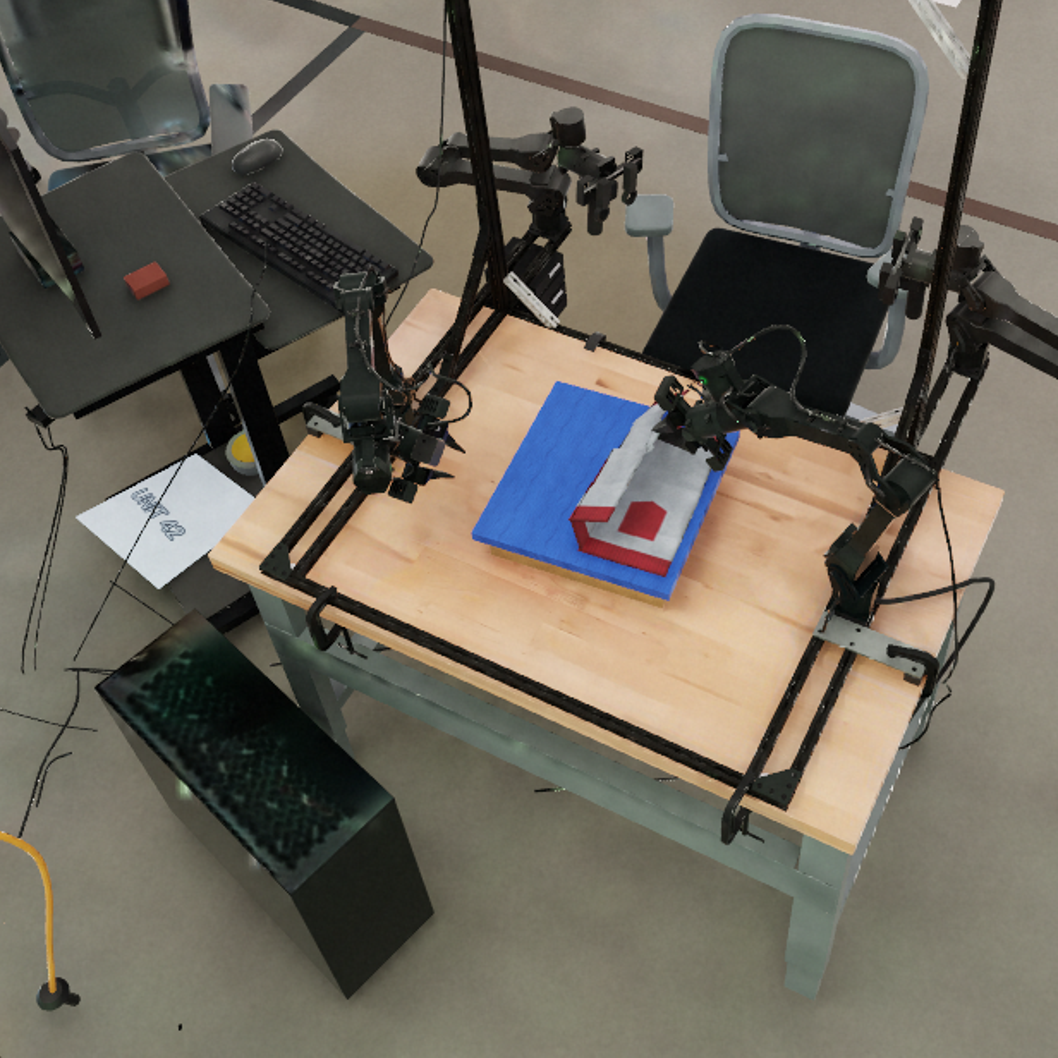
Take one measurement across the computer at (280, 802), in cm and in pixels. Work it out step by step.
Physical span ≈ 77.7 cm
Edges: (140, 651), (407, 939)
Span in pixels = √((407 - 140)² + (939 - 651)²) = 393 px
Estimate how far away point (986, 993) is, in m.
2.769
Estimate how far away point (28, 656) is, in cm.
336.3
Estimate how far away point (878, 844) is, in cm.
297.6
